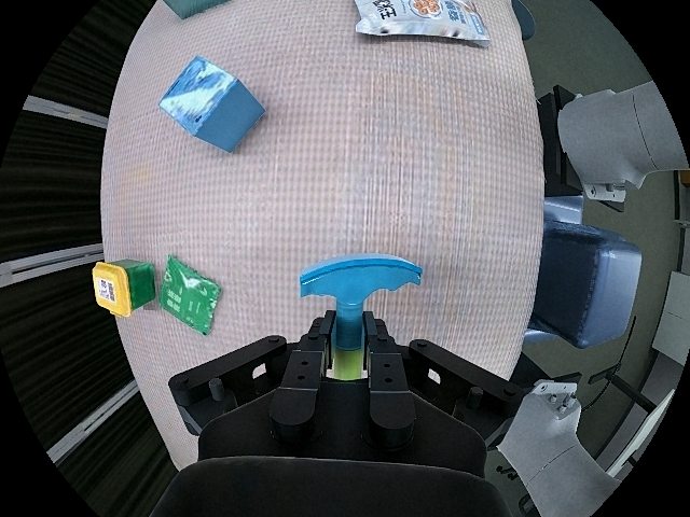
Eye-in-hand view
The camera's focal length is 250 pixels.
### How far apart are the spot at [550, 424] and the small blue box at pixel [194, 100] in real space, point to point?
24.5 inches

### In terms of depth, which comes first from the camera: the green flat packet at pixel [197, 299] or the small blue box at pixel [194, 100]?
the small blue box

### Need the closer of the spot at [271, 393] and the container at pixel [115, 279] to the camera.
the spot at [271, 393]

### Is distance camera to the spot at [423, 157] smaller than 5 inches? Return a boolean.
false

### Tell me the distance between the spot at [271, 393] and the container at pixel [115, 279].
12.0 inches

